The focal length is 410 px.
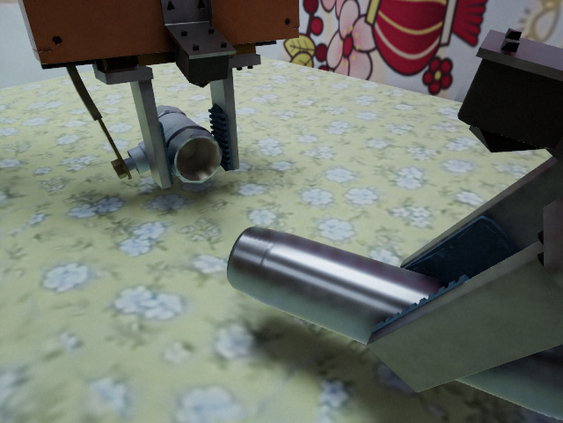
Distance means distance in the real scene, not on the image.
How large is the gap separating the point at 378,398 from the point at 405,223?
13.7 cm

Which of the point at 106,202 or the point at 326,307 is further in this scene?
the point at 106,202

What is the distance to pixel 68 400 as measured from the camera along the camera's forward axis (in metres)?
0.17

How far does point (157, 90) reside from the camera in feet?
1.73

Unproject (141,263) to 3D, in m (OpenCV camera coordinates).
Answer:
(-0.084, 0.031, 0.248)

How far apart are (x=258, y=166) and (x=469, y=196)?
169 millimetres

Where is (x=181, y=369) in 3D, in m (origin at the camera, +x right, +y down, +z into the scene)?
(-0.045, 0.071, 0.187)

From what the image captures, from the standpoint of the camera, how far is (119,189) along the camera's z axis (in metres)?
0.32

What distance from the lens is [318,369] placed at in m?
0.19

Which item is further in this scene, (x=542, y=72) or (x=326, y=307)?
(x=326, y=307)

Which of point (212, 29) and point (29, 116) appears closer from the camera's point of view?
point (212, 29)

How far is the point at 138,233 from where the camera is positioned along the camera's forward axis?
0.892 ft

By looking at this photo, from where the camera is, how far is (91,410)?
0.560ft

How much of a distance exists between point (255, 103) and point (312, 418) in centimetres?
38.5

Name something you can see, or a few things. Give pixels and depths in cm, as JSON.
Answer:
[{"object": "silver steel pipe", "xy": [264, 265], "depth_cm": 16.5}]

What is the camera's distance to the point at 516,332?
10.9 cm

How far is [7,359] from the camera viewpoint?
19.1 centimetres

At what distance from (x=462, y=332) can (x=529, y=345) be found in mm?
16
